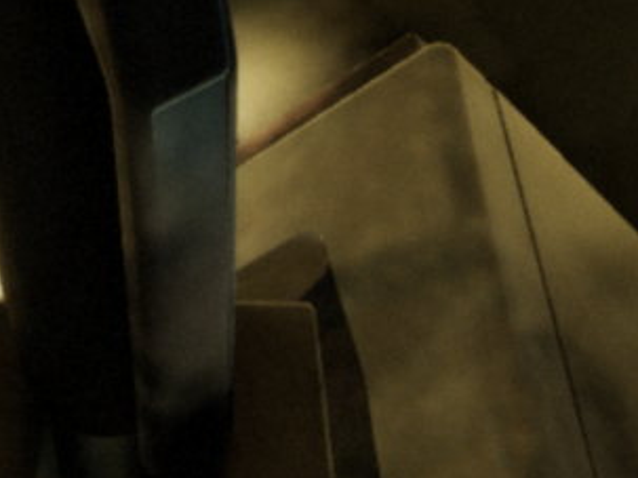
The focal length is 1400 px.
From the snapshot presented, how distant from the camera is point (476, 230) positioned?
309 millimetres

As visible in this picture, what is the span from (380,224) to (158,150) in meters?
0.277

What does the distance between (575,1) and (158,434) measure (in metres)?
0.332

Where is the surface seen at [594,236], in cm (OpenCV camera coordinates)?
(7.2, -0.1, 37.8)

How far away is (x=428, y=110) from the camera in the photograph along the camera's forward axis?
1.118ft

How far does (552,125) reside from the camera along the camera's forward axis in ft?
1.366

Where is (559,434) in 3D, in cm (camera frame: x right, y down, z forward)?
(4.7, 3.8, 28.4)

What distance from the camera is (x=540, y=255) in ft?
1.086

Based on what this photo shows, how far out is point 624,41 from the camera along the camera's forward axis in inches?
15.56

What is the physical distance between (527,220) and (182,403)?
276 mm

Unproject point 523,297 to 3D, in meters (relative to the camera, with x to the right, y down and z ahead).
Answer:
(0.044, 0.013, 0.307)

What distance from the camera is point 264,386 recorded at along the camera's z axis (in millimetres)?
76

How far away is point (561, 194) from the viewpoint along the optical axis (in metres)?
0.371

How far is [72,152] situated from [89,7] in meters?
0.010

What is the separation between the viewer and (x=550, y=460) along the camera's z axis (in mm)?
274

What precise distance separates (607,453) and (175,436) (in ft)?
0.804

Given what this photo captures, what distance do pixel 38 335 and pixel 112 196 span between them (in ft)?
0.041

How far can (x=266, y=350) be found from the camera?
0.079m
